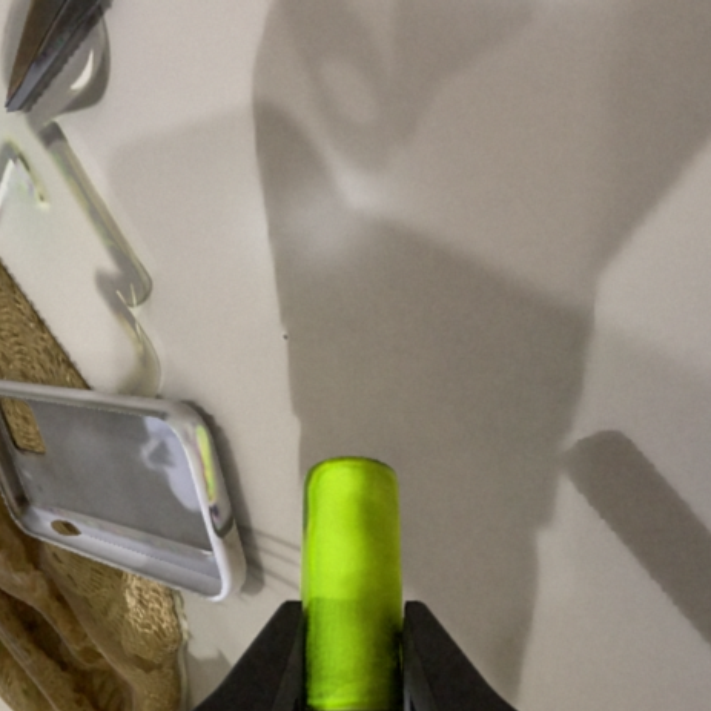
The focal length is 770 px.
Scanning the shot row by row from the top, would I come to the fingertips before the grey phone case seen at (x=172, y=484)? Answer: no
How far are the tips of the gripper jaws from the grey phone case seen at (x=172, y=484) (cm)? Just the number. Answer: 15.6
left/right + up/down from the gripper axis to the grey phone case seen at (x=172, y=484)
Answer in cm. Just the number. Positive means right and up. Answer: [-6.2, -5.3]
